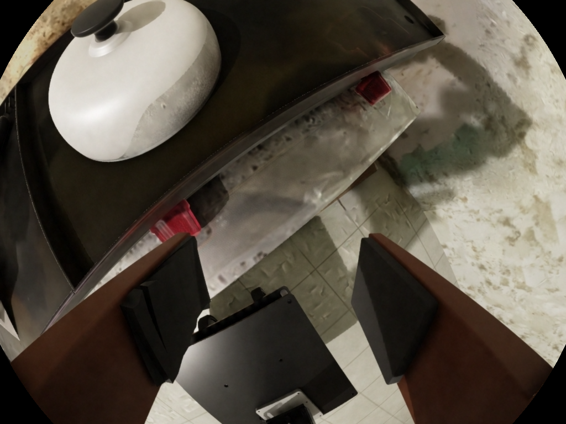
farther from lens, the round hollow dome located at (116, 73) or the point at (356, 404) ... the point at (356, 404)
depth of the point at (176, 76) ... 102 mm
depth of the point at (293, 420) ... 451 mm
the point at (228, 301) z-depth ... 882 mm
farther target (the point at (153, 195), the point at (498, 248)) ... the point at (498, 248)
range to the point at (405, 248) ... 1070 mm
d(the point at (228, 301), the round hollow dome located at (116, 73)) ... 945 mm
